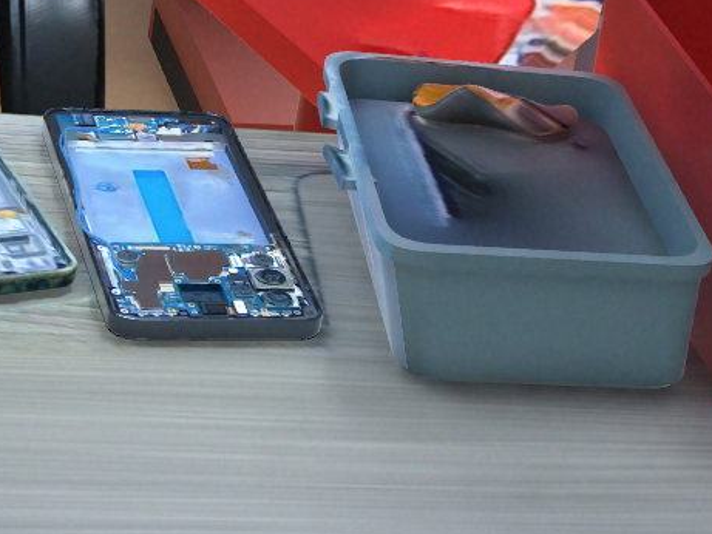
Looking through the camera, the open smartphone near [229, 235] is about 82.1 cm away.
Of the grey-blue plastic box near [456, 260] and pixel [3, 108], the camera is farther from pixel [3, 108].
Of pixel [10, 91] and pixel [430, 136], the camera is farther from pixel [10, 91].
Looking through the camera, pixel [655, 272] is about 75.5 cm away.
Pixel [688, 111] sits 81.8 cm from the camera.
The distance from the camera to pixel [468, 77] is 87.5 cm.
